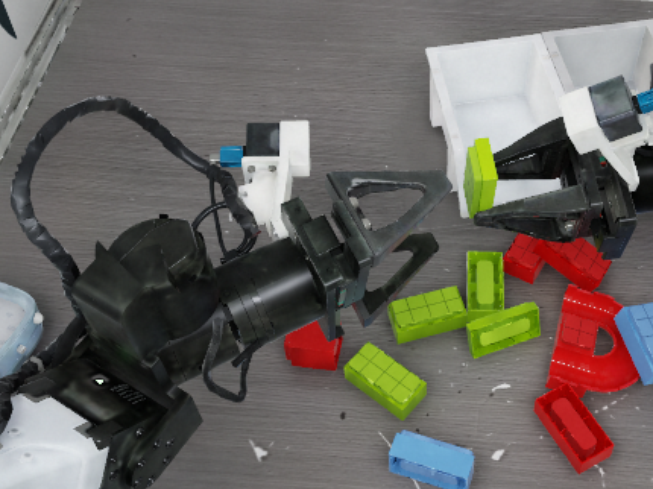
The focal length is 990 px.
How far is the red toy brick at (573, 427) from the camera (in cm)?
75.4
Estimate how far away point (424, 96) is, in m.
1.065
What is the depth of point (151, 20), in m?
1.146
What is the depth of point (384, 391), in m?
0.807
